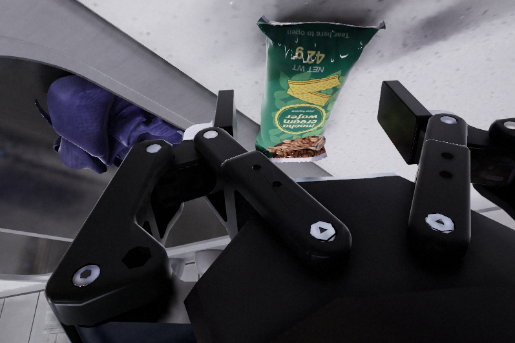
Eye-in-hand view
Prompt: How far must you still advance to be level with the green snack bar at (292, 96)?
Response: around 0.2 in

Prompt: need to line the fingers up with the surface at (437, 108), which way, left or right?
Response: right

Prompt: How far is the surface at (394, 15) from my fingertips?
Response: around 2.2 in

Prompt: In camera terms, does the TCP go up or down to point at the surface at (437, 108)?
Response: down

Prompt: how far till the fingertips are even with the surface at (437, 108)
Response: around 2.3 in

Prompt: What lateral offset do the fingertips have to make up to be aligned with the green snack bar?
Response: left 0.2 in

